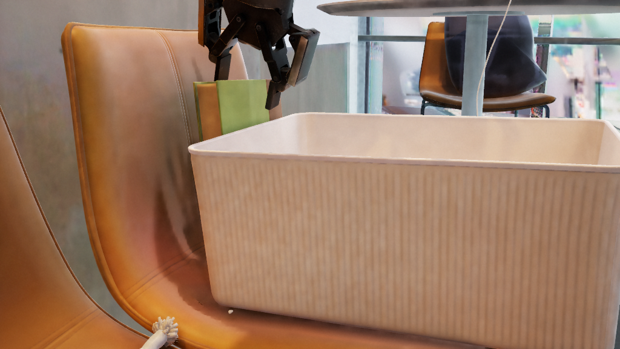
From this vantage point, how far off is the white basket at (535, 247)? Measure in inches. 16.9
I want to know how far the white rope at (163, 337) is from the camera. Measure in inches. 18.5
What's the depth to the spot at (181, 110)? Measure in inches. 26.2
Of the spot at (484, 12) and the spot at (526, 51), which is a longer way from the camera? spot at (526, 51)
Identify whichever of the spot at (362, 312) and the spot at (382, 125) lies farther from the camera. spot at (382, 125)
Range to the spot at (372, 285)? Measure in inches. 19.2
